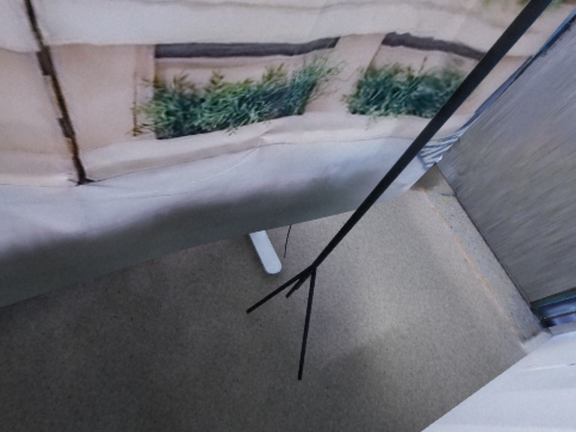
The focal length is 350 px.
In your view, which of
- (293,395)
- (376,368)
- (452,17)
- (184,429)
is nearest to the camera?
(452,17)

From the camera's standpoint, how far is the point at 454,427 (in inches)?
46.87

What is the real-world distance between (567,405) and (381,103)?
1055 mm

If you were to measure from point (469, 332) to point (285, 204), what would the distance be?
1.322 metres

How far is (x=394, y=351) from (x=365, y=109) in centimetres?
120.9

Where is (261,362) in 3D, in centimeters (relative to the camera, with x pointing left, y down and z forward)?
(9.5, 54.2, 129.6)

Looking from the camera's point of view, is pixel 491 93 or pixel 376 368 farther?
pixel 376 368

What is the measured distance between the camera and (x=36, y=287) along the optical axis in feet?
1.974

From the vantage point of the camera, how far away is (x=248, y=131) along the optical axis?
476mm

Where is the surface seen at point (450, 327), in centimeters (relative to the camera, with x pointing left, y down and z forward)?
(-74.4, 50.8, 155.5)

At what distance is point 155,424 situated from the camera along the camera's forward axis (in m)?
1.134

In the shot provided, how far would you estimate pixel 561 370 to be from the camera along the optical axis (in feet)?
3.988

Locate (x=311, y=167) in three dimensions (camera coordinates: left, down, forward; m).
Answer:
(-0.044, -0.088, 0.619)

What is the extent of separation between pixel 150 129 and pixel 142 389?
1083 millimetres

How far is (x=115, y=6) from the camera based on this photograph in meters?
0.249

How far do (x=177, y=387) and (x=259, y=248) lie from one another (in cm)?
58.2

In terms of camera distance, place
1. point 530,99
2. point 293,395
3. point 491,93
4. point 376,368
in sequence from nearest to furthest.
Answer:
point 491,93
point 293,395
point 376,368
point 530,99

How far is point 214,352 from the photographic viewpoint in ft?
4.180

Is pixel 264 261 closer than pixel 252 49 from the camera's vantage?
No

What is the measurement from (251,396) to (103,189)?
105.0 centimetres

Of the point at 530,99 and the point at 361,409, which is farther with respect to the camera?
the point at 530,99

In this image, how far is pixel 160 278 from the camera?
1354 millimetres

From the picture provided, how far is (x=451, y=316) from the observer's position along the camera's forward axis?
5.195ft
